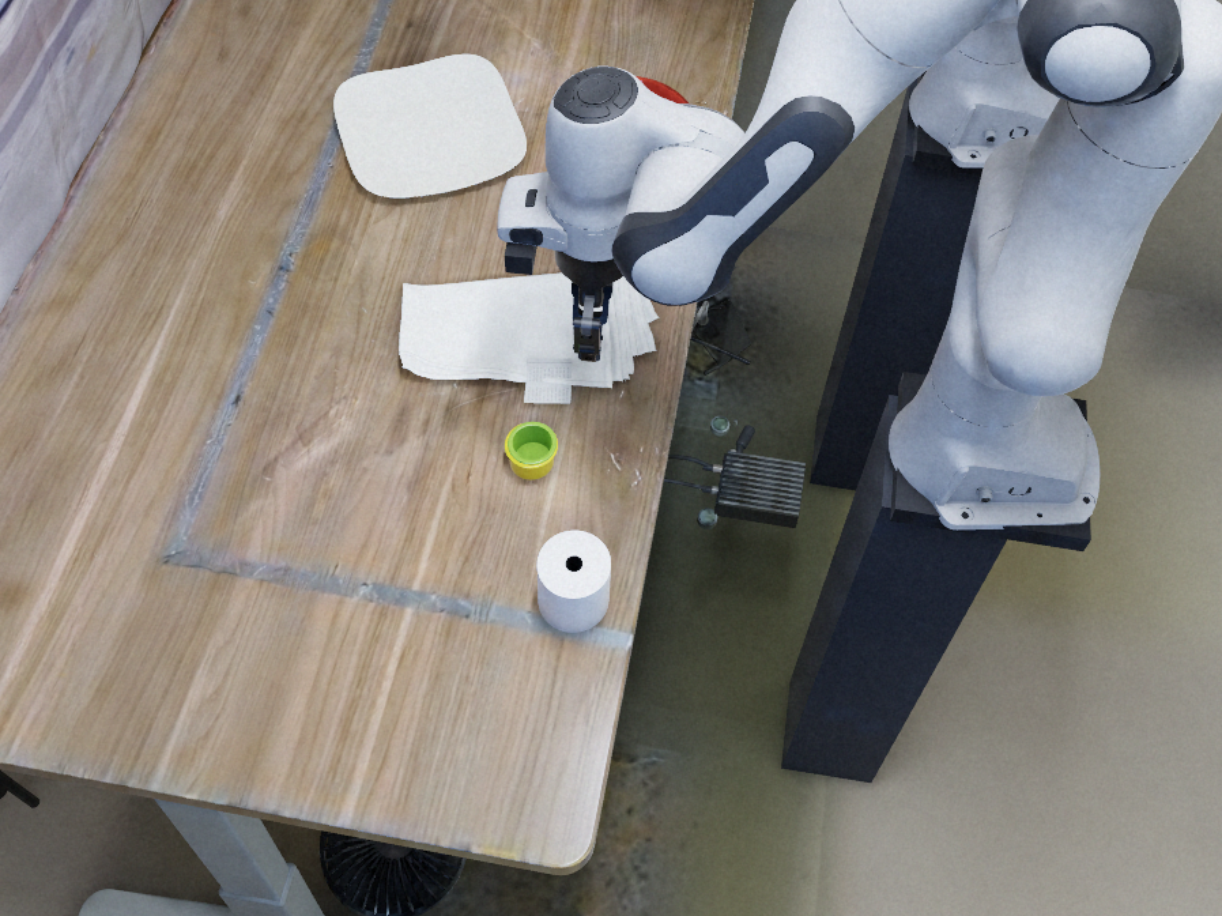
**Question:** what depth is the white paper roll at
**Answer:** From the lens, the white paper roll is about 4.3 ft away.

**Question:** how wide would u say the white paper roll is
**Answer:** The width of the white paper roll is 0.2 ft.

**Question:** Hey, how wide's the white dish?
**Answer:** From the image, the width of the white dish is estimated at 0.7 ft.

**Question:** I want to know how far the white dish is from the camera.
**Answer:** The camera sees the white dish at a depth of 5.8 ft.

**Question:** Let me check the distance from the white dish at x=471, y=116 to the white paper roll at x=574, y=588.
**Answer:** Taking depth into account, the white dish at x=471, y=116 and the white paper roll at x=574, y=588 are 2.2 ft apart.

